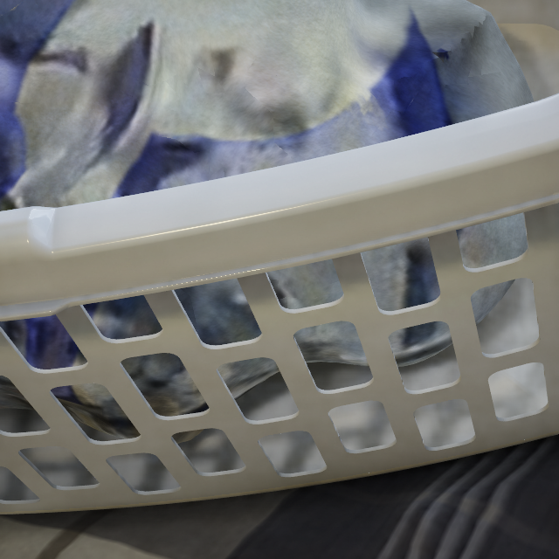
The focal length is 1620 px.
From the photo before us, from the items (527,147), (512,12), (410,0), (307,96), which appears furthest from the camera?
(512,12)

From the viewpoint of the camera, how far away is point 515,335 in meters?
0.753

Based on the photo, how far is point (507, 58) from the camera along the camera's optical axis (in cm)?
75.7

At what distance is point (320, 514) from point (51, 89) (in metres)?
0.217

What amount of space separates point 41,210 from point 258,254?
7.0cm

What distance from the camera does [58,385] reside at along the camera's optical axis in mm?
613

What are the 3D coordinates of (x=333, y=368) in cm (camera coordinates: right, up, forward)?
(2.5, -4.2, 76.2)

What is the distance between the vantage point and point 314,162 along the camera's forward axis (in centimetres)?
50.1

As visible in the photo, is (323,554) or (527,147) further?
(323,554)

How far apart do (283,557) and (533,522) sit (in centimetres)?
10.5

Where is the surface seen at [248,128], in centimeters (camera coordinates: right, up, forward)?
(-1.3, 6.1, 65.7)

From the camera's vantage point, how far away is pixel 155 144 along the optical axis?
0.670m

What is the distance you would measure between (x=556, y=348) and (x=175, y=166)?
171 mm

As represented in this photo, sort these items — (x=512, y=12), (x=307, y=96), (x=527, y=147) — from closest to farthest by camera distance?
(x=527, y=147)
(x=307, y=96)
(x=512, y=12)

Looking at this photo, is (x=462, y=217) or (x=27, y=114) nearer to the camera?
(x=462, y=217)

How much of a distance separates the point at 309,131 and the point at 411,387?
5.79 inches

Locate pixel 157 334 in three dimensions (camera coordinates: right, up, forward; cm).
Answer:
(-4.4, -2.0, 58.4)

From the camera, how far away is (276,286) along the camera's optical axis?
675mm

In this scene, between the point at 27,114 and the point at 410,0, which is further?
the point at 410,0

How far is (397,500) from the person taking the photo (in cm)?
70.4

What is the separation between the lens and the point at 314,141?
66.3cm

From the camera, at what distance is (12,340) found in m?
0.684

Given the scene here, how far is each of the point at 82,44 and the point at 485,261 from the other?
0.637ft
